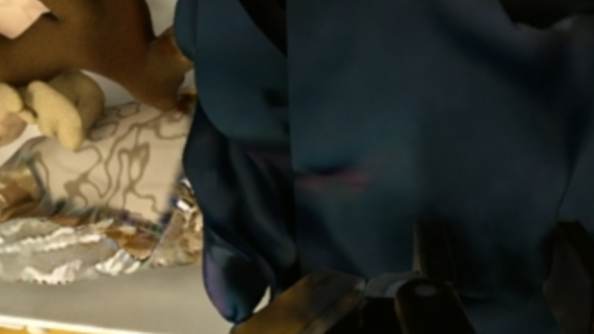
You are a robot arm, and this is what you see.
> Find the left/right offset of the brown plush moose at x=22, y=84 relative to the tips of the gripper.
28.4 cm to the left
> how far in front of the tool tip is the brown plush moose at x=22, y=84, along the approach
29.5 cm
